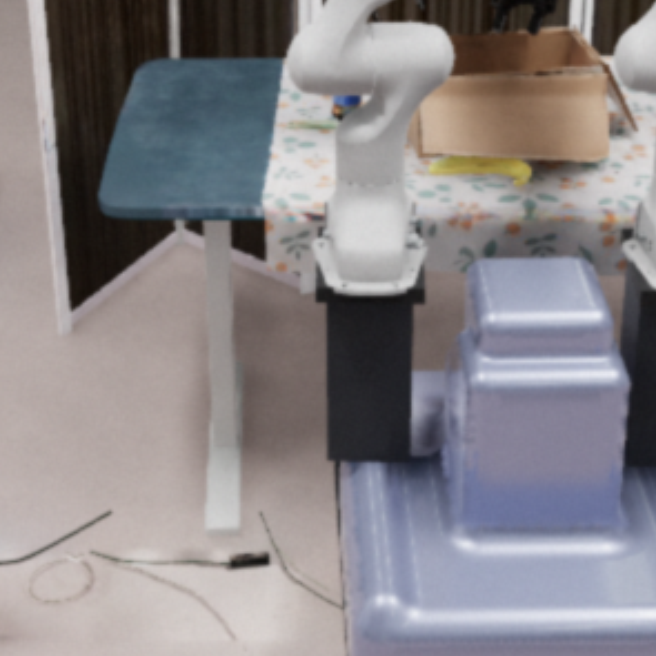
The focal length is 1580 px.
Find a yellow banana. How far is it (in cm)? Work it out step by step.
Position in the image: (521, 172)
Endpoints: (438, 161), (531, 174)
Apparent size = sqrt((531 - 438)^2 + (174 - 161)^2) = 94 px
Real size: about 16.7 cm
Distance = focal length * real size / apparent size = 1580 * 16.7 / 94 = 280.7 cm
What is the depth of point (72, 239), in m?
3.79
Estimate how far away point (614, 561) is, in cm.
247.2
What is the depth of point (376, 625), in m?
2.37
